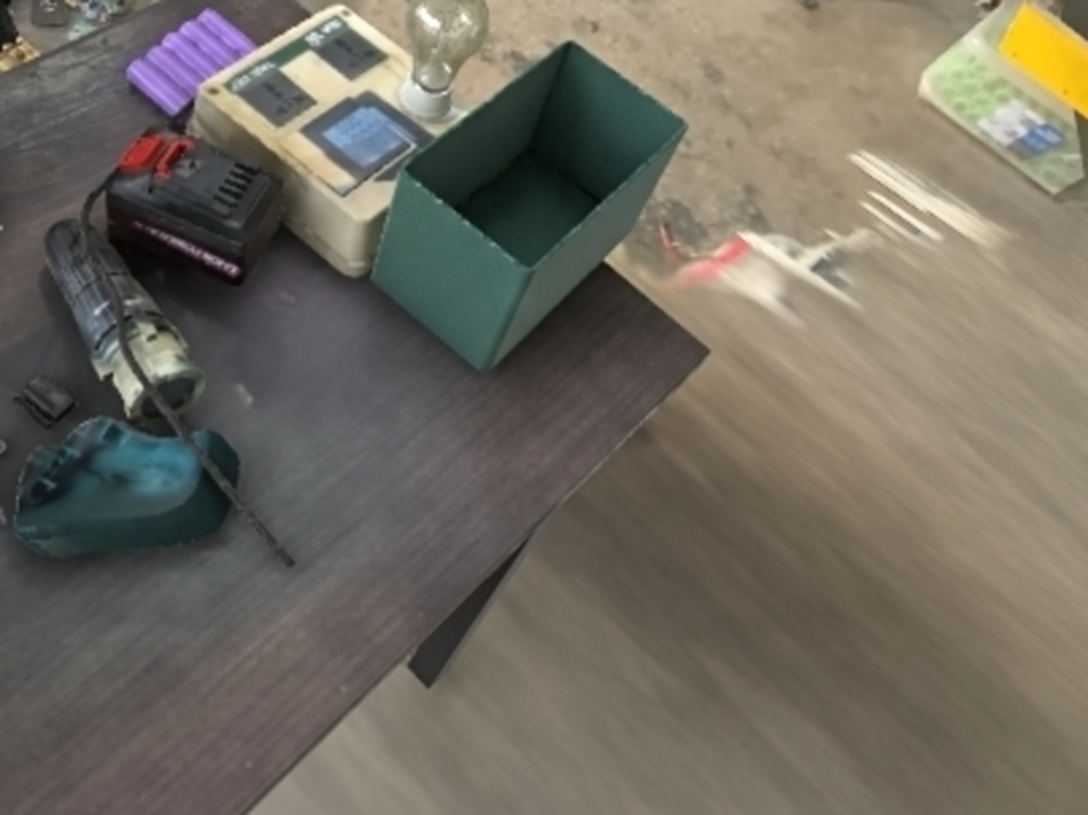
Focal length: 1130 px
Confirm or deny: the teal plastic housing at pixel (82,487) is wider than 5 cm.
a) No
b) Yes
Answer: b
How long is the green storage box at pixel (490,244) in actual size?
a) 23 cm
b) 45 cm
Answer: a
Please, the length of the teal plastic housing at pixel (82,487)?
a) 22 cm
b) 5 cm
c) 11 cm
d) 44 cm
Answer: c
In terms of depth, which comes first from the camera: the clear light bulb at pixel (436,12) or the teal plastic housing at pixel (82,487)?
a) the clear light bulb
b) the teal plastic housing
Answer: b
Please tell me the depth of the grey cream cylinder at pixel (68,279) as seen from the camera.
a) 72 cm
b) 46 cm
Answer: a
